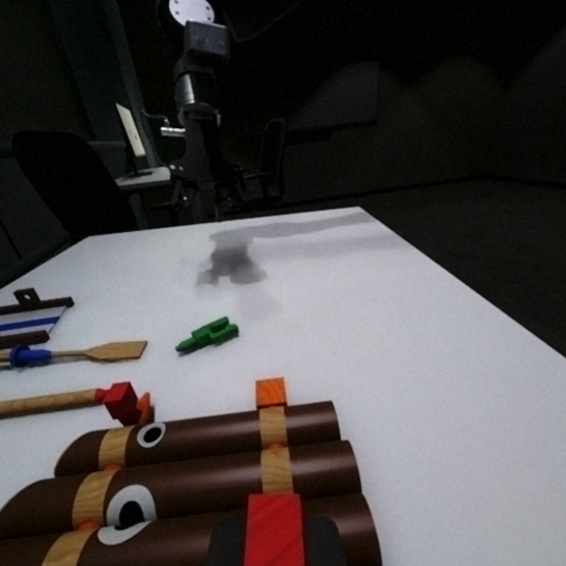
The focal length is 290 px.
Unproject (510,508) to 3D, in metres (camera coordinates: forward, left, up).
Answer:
(0.154, -0.121, -0.121)

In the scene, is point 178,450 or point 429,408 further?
point 429,408

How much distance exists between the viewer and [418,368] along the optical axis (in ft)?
0.817

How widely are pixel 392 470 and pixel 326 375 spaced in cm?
8.7

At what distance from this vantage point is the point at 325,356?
0.270 m

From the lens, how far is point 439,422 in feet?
0.662

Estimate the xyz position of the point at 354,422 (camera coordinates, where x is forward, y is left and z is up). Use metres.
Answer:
(0.206, -0.051, -0.101)

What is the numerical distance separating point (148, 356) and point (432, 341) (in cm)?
28.0

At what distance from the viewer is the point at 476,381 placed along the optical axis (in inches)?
9.13

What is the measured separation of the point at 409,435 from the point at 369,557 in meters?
0.088

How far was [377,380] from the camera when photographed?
0.788 ft

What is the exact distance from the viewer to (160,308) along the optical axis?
14.80 inches

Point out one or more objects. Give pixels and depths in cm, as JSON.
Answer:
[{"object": "green forked peg", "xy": [201, 337], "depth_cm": 28.9}, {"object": "oar", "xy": [19, 355], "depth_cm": 28.3}, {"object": "sail", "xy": [27, 326], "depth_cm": 35.7}]

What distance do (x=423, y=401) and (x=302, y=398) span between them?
9.1 centimetres

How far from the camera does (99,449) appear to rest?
173mm

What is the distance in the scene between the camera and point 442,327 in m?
0.296

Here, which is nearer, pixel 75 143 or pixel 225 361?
pixel 225 361

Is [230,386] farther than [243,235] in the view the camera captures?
No
